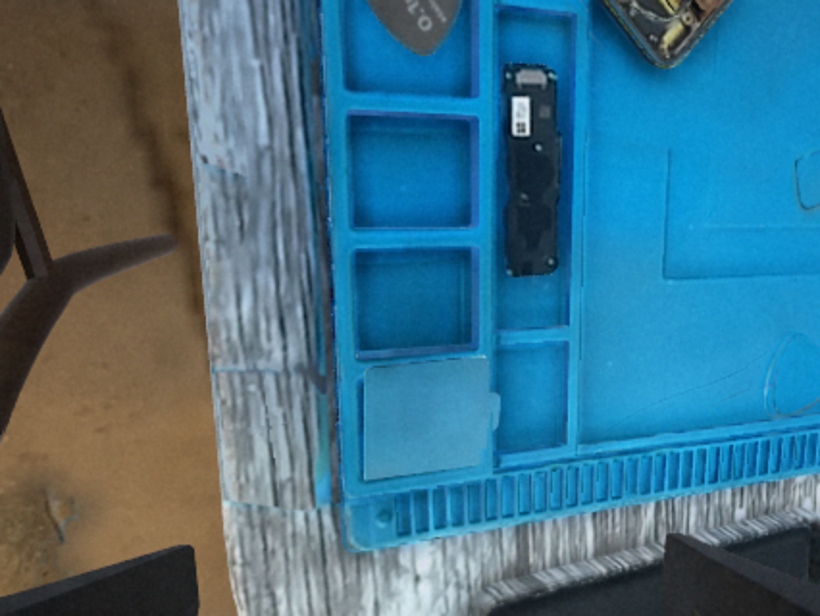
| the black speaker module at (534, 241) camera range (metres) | 0.199 |
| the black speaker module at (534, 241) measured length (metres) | 0.069 |
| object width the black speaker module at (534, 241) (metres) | 0.019 |
